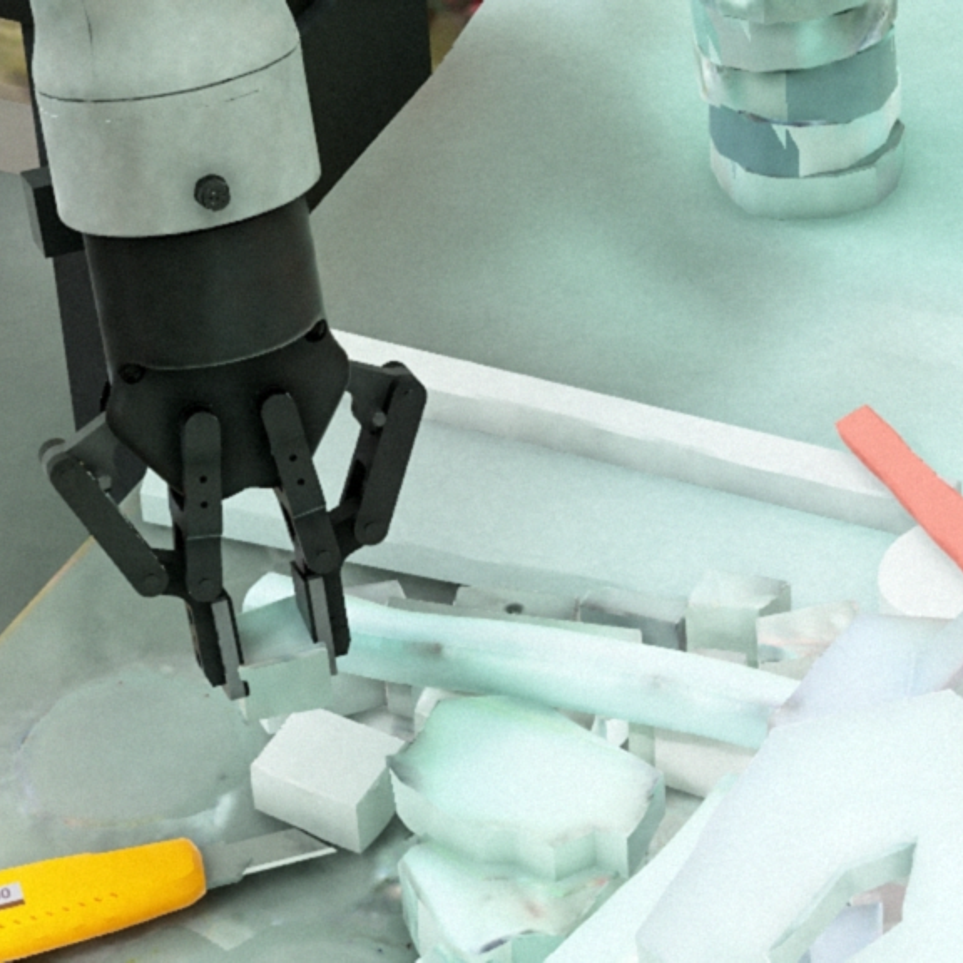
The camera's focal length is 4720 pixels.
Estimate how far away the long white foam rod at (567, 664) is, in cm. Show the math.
True span ~ 2.7 cm
Opposite edges: (560, 707), (573, 632)
Span in pixels = sqrt((573 - 560)**2 + (707 - 632)**2) = 76 px
Depth = focal length * true span / span in pixels = 4720 * 2.7 / 76 = 167.7 cm
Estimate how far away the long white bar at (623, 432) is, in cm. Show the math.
True span ~ 2.6 cm
Opposite edges: (616, 464), (631, 401)
Span in pixels = sqrt((631 - 616)**2 + (464 - 401)**2) = 65 px
Depth = focal length * true span / span in pixels = 4720 * 2.6 / 65 = 188.8 cm
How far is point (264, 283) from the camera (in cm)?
153.8
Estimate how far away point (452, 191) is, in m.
2.02
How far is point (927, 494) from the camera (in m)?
1.78
